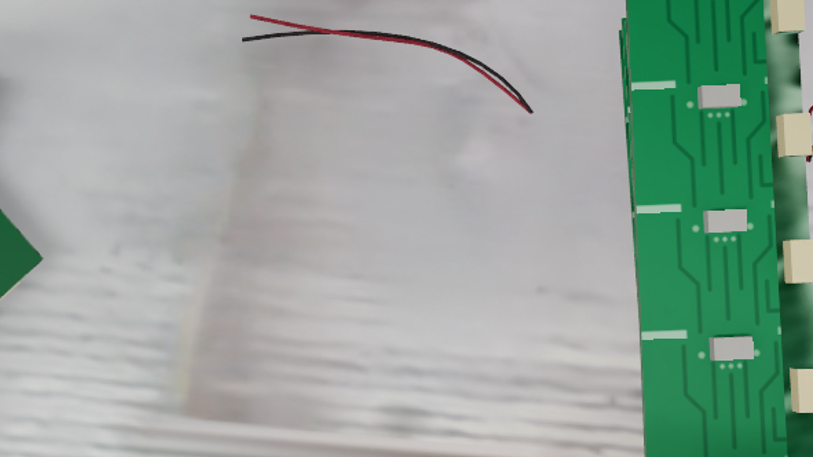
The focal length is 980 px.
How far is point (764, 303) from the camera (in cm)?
17.6
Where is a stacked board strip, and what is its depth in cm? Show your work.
Position in the image: (718, 317)
Edge pixels: (638, 298), (812, 289)
Size in the image = √((812 - 638)² + (298 - 289)²) = 174 px
Actual size ≈ 3.1 cm
Distance = focal length · actual size / size in the image = 980 · 3.1 / 174 = 17.5 cm
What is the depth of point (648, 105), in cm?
17.9
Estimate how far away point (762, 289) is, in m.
0.176
